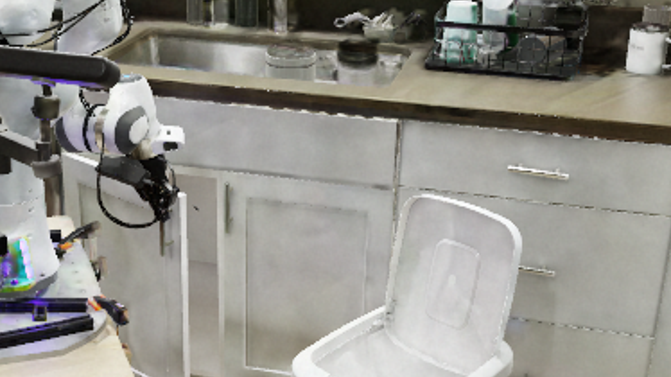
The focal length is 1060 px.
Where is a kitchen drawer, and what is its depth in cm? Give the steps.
Position in the image: (587, 171)
Opposite edges: (536, 200), (544, 133)
Span in the image = √((544 - 536)² + (200 - 133)²) = 67 px
True span ≈ 15.4 cm
Depth = focal length · true span / span in the image = 1060 · 15.4 / 67 = 243.6 cm
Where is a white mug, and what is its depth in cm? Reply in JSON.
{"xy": [652, 49], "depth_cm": 249.0}
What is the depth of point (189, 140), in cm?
248.8
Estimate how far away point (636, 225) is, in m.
2.277
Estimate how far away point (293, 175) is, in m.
2.446
